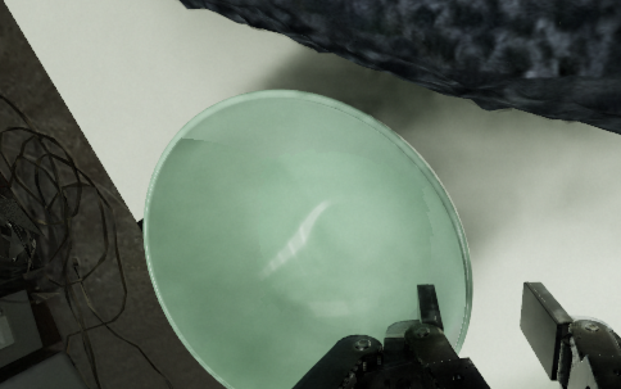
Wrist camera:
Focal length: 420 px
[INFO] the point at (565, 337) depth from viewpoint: 11.1cm
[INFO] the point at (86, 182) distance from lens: 147.7cm
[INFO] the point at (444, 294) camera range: 20.6cm
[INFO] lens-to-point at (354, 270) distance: 26.5cm
